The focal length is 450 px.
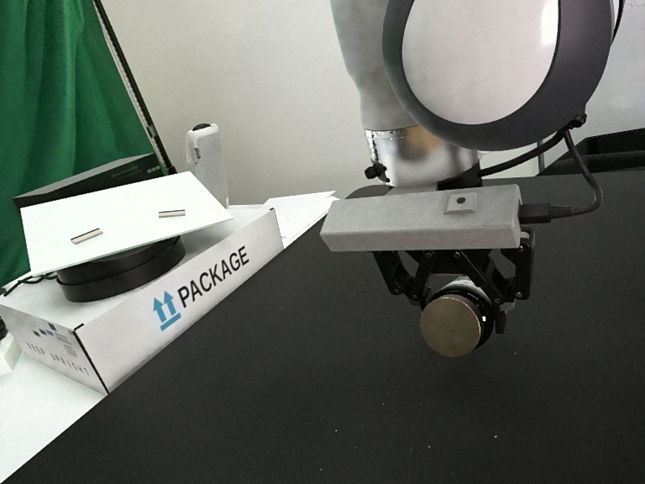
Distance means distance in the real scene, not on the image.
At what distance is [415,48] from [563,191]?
0.760 metres

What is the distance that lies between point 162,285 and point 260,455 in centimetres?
34.5

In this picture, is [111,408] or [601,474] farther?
[111,408]

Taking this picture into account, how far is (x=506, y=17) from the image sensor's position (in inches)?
6.87

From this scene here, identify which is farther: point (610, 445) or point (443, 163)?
point (610, 445)

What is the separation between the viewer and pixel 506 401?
436 mm

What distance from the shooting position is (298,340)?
2.022ft

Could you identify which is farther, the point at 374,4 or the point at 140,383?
the point at 140,383

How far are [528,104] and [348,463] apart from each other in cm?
35.3

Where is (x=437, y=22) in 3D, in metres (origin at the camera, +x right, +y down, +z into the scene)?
(0.048, -0.092, 0.188)

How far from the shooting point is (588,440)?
0.378m

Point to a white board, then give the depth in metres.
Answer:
(133, 208), 0.775 metres

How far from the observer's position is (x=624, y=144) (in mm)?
1379

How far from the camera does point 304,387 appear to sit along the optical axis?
0.527 m

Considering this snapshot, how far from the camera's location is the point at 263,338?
0.644m

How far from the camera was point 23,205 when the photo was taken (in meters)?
0.847

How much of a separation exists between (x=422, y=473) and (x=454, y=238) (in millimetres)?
227

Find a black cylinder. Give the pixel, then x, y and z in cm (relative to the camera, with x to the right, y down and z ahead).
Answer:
[102, 285], at (-32.4, 6.3, 66.3)

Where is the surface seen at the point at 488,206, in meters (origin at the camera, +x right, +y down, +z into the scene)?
(0.102, -0.022, 0.277)
